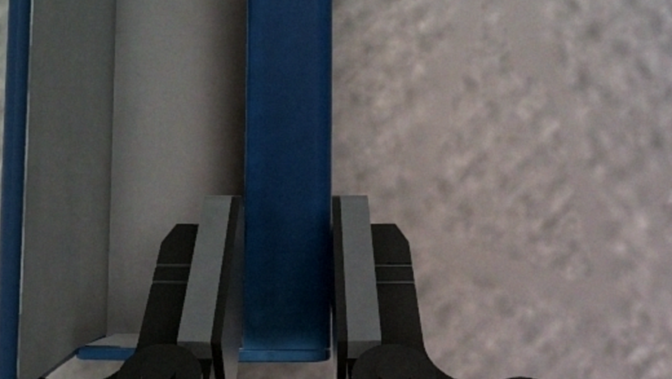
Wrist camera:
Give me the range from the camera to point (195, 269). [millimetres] Maybe 134 millimetres.
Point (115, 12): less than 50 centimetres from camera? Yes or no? yes
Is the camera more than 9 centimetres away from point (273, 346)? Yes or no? yes
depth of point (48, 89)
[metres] Approximately 0.117 metres.
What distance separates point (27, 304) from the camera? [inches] It's 4.1 inches away.
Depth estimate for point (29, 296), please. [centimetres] It's about 10.5 centimetres away.
